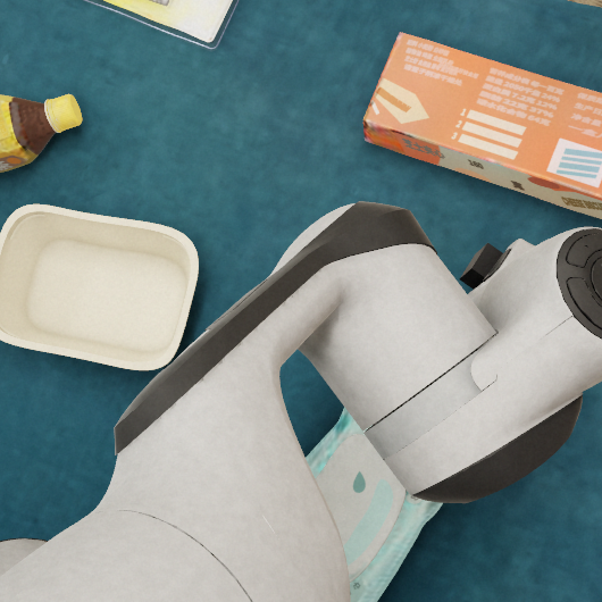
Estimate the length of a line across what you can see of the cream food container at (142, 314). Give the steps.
True span ≈ 12.7 cm
Opposite edges: (75, 357), (104, 215)
Span in pixels = √((104 - 75)² + (357 - 215)²) = 145 px
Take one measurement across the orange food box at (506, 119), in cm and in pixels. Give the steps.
True span ≈ 10.2 cm
Opposite edges: (486, 181), (523, 69)
Span in pixels = √((523 - 486)² + (181 - 69)²) = 118 px
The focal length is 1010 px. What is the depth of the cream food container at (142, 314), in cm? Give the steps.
Distance = focal length · true span / span in pixels = 1010 · 12.7 / 145 = 88.5 cm
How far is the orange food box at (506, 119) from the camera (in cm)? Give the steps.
Distance = focal length · true span / span in pixels = 1010 · 10.2 / 118 = 87.3 cm
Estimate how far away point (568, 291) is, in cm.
52.6
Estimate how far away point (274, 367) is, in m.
0.45
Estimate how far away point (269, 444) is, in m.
0.40
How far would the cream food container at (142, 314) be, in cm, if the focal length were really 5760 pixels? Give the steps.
Distance = focal length · true span / span in pixels = 5760 · 12.7 / 145 = 504.5 cm
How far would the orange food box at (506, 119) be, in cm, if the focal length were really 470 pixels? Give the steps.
Distance = focal length · true span / span in pixels = 470 · 10.2 / 118 = 40.6 cm
